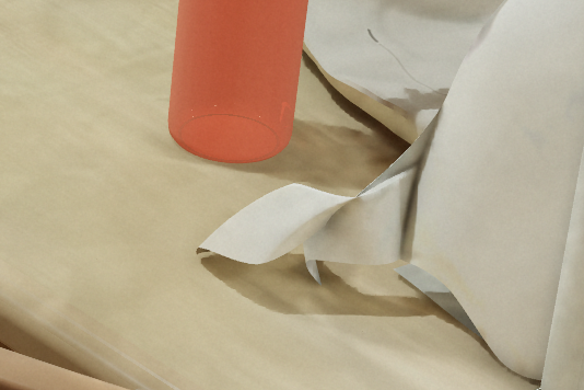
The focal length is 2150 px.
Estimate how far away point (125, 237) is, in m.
1.33
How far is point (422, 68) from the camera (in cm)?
153.6
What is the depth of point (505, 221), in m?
1.25
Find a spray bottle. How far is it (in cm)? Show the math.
Pixel: (212, 67)
Opposite edges: (178, 9), (305, 23)
Apparent span = √((305 - 178)² + (23 - 9)²) = 128 px
Real span ≈ 8.3 cm
Depth = focal length · real span / apparent span = 2150 · 8.3 / 128 = 139.4 cm
